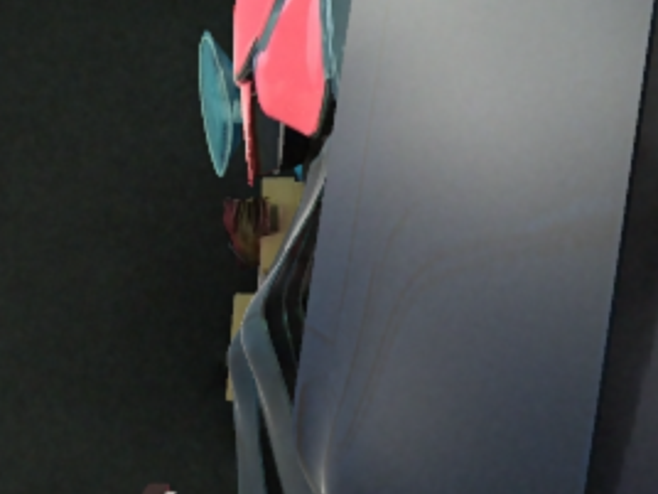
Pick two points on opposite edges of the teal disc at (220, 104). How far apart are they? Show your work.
True span ≈ 28.2 cm
Edges: (209, 34), (230, 160)
Span in the image = √((230 - 209)² + (160 - 34)²) = 128 px
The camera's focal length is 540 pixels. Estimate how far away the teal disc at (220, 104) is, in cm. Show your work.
Depth = focal length · true span / span in the image = 540 · 28.2 / 128 = 119.0 cm
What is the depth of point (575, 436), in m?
0.09
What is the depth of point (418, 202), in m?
0.11
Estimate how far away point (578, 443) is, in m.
0.09
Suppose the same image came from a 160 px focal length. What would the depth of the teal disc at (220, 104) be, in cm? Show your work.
Depth = focal length · true span / span in the image = 160 · 28.2 / 128 = 35.2 cm
